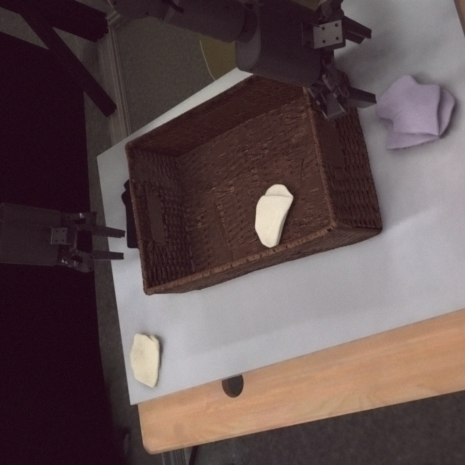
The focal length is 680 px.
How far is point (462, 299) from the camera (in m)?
0.881
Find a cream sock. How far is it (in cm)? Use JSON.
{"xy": [266, 212], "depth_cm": 108.2}
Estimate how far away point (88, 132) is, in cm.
250.0
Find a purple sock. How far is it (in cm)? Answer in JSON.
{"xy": [417, 101], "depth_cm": 92.3}
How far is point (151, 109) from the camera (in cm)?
228.5
